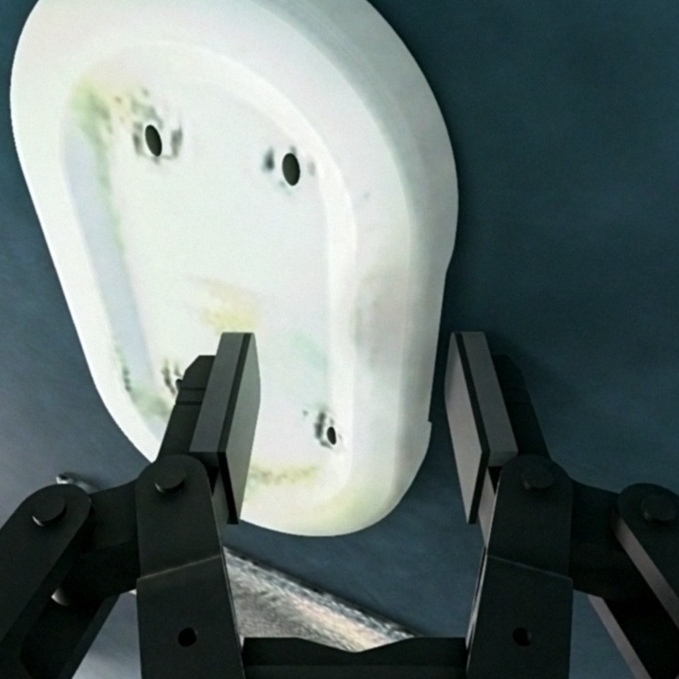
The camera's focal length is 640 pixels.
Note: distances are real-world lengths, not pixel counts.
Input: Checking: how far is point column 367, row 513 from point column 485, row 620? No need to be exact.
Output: About 0.10 m
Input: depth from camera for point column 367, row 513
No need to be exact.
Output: About 0.18 m
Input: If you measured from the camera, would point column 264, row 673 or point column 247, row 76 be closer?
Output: Point column 264, row 673
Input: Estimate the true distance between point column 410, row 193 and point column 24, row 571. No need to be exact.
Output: About 0.09 m
